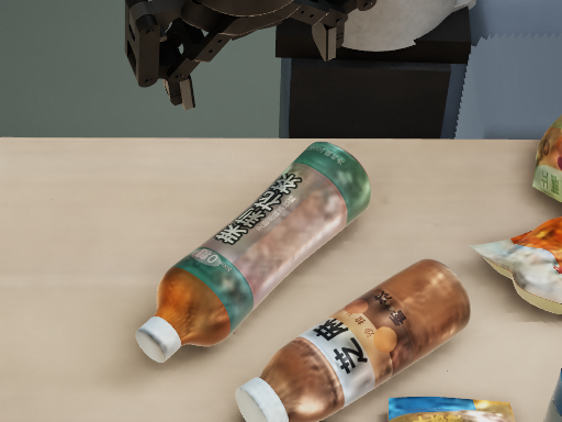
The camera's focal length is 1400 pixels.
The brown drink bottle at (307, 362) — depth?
95.8 cm
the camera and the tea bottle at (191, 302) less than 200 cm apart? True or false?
true
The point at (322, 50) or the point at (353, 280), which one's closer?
the point at (322, 50)
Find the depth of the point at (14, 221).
110.8 cm
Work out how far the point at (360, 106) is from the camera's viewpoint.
126.9 cm
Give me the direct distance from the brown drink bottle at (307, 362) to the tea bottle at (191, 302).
9.6 cm
